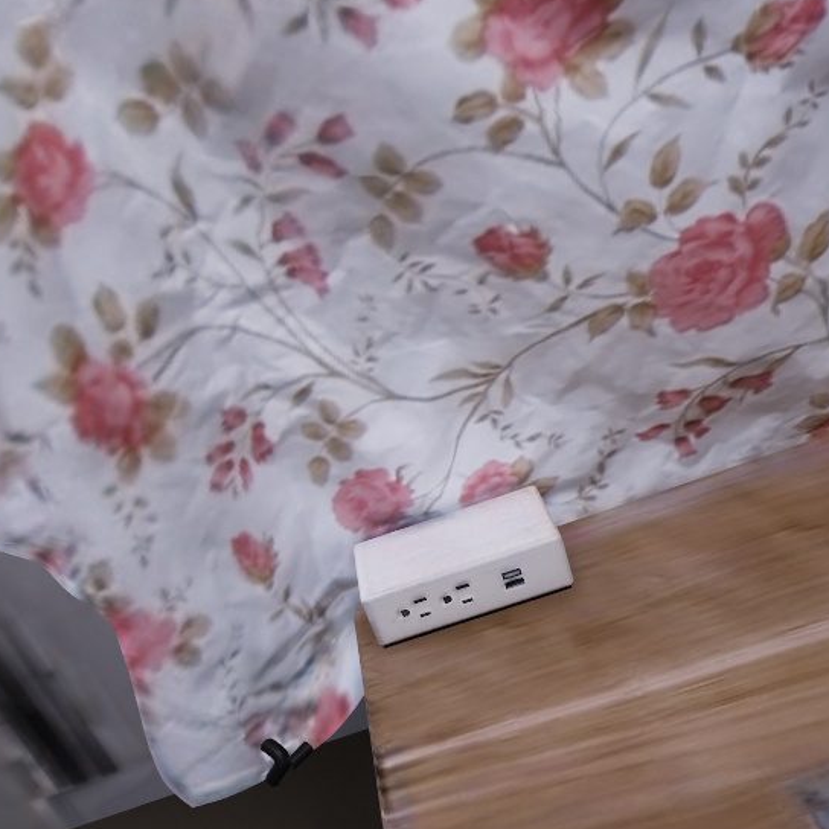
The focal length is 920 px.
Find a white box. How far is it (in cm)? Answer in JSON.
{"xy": [485, 538], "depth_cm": 63.3}
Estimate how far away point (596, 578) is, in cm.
63.2
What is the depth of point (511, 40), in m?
0.467
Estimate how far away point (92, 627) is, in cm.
161.0
